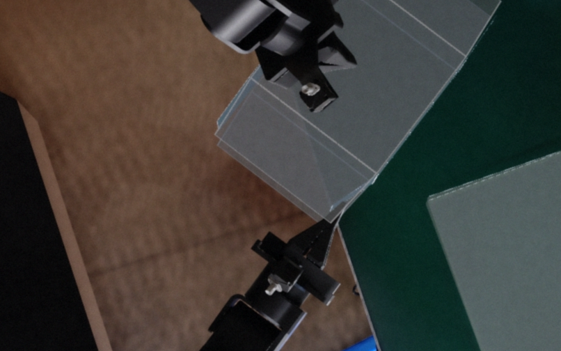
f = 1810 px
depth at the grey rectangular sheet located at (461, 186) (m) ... 2.03
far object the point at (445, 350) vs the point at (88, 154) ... point at (88, 154)
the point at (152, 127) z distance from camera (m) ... 2.79
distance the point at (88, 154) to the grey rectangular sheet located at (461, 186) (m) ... 0.91
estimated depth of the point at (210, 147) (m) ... 2.79
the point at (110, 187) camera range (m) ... 2.78
